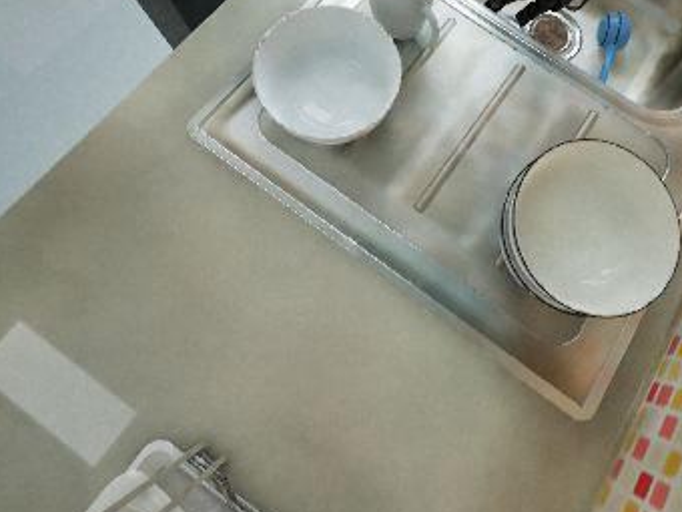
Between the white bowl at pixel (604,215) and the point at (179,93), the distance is 460 mm.
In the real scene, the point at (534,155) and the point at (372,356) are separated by 267 mm, point to point.
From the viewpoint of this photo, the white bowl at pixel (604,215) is 467 mm away.
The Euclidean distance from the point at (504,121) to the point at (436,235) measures 152 mm.
